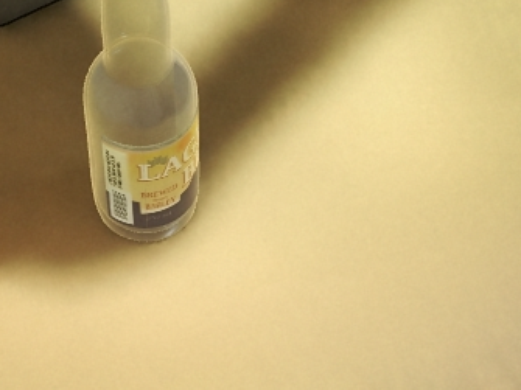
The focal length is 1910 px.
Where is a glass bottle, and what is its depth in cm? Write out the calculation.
Pixel: (150, 139)
Edges: (85, 81), (195, 81)
Size in pixels = 195 - 85 = 110 px
Real size ≈ 5.8 cm
Distance = focal length * real size / size in pixels = 1910 * 5.8 / 110 = 100.7 cm
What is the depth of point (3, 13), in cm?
117.5
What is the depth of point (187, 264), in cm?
108.1
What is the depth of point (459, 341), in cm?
104.1
